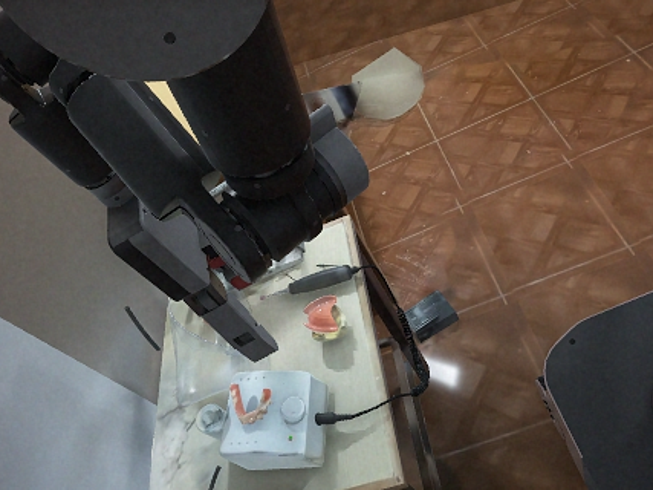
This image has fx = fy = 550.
Prompt: What depth would a depth sensor at the camera report for the pink denture @ x=253, y=417? A rough figure will do. Tell me briefly.
Response: 73 cm or so.

Prompt: Guess how far the spot at x=266, y=19 is from the lens. A rough figure will do. Tell me briefly.
Response: Roughly 33 cm from the viewpoint.

Prompt: In this picture, how far from the camera is the cream plaster dental cast @ x=338, y=314? A rough figure will do. Tell me briefly.
Response: Around 85 cm.

Prompt: More than 50 cm between the camera and the grey rotary handpiece @ x=341, y=273?
Response: Yes.

Prompt: distance from the white control box @ x=254, y=450 to the black coiled cord @ x=416, y=359? A rough figure will do. Tell me briefly.
Response: Just about 35 cm.

Prompt: Estimate the camera's range to the black coiled cord @ x=416, y=359. A rough figure will do. Tell me briefly.
Response: About 95 cm.

